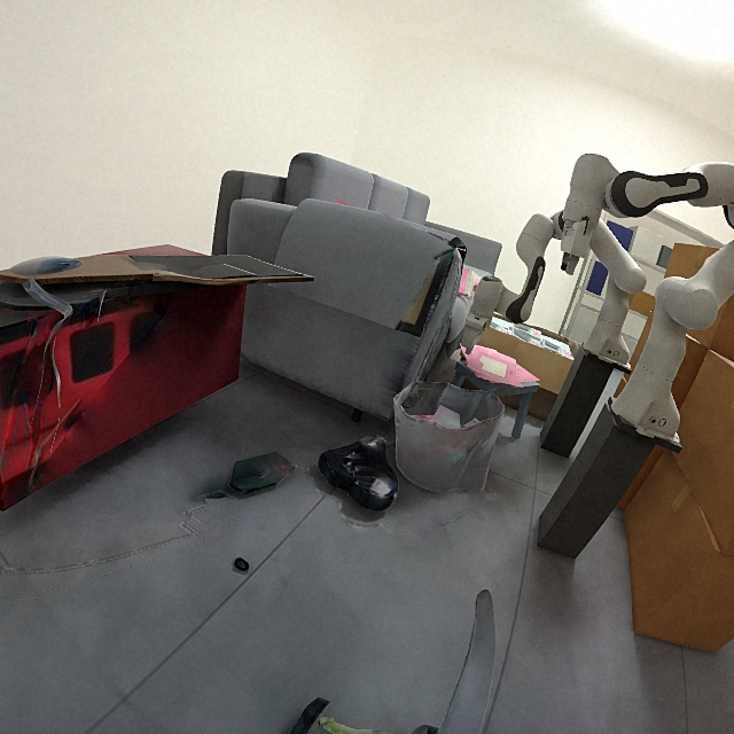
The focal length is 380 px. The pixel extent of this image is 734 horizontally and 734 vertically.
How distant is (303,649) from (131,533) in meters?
0.484

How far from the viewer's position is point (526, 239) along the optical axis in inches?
48.50

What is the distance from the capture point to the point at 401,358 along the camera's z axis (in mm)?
1165

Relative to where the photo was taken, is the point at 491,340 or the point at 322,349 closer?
the point at 322,349

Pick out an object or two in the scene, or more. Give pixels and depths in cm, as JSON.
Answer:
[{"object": "glossy black bag", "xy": [368, 470], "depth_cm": 107.6}, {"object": "translucent grey container", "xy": [463, 440], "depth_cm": 105.4}, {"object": "dark grey sheet", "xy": [186, 267], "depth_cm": 85.4}, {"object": "cardboard carton", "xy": [671, 570], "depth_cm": 68.9}, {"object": "grey sofa", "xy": [407, 278], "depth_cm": 100.6}, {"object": "flat dark green slab", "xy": [250, 469], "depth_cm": 102.8}]

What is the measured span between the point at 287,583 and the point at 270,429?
59.3 cm

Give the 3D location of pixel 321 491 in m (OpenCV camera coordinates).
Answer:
(-0.130, 0.357, 1.052)

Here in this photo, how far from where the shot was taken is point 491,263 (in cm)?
293.4

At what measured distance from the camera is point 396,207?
221.4 cm

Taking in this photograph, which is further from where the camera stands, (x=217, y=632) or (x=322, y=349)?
(x=322, y=349)

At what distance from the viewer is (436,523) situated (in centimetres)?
102.5

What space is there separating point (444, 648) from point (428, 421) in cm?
59.8

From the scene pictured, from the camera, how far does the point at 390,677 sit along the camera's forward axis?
1.925 feet

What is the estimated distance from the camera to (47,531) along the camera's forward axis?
24.96 inches

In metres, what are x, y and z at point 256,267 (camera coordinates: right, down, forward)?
(-0.297, -0.266, 0.972)

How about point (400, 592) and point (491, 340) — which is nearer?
point (400, 592)

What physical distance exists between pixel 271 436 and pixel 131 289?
68.7cm

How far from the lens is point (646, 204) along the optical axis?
0.584 meters
